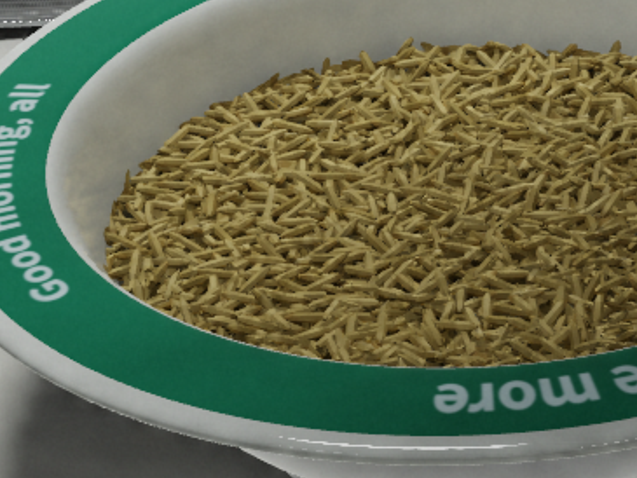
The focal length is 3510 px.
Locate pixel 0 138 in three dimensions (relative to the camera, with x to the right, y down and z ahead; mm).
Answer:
(-49, -15, 536)

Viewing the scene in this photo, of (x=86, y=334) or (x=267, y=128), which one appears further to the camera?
(x=267, y=128)

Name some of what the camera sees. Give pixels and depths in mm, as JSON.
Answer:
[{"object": "rice", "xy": [414, 147], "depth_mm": 556}]

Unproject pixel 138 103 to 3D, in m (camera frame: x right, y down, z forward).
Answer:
(-0.029, -0.022, 0.558)

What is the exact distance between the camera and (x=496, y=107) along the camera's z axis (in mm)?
565

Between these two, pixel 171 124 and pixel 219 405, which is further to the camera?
pixel 171 124

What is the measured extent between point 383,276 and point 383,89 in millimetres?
65

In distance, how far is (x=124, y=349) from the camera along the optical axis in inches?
18.97

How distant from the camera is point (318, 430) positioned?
46.2 cm

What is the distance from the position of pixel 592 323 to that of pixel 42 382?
0.106 meters

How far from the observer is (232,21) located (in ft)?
1.878

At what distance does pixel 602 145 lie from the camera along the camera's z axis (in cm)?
55.0

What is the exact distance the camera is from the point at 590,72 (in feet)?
1.905

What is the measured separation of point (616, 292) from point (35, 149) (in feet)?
0.303

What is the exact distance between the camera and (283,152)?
0.559 meters

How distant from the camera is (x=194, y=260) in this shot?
52.8 cm

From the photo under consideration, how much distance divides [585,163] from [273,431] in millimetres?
101
